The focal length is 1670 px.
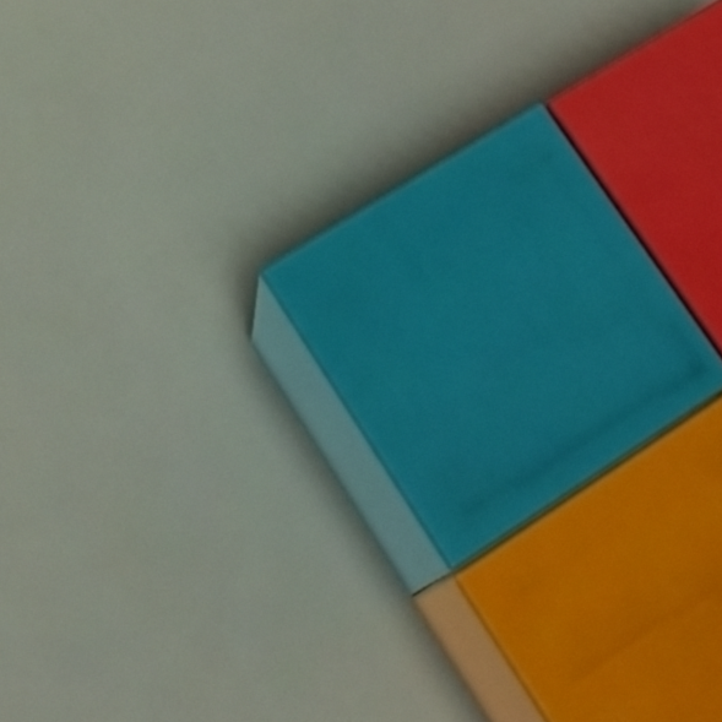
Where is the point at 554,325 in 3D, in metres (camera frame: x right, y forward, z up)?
(0.022, 0.192, 0.004)

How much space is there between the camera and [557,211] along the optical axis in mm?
195

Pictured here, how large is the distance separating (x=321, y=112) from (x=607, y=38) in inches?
1.74

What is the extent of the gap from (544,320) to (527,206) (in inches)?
0.54

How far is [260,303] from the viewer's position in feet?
0.661

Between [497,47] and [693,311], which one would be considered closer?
[693,311]

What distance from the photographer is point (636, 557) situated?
187 mm

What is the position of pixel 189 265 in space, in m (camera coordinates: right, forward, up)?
(-0.024, 0.231, 0.013)

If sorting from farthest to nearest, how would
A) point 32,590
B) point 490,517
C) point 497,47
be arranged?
point 497,47 → point 32,590 → point 490,517

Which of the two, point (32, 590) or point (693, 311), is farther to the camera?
point (32, 590)

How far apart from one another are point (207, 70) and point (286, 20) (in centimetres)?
1.4

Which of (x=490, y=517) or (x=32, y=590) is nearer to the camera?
(x=490, y=517)

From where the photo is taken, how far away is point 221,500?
225mm

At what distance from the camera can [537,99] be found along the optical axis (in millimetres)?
240

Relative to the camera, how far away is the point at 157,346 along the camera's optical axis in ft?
0.748

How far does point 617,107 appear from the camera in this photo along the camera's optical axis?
0.650 feet

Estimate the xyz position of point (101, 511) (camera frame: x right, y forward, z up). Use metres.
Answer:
(-0.034, 0.223, -0.020)

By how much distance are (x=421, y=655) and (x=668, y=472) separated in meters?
0.050

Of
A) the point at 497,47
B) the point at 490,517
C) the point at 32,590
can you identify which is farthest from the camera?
the point at 497,47

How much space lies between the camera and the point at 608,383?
191 mm

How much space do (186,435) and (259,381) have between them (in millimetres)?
12

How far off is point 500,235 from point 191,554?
0.063m

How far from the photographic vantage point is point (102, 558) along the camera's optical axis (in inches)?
8.73
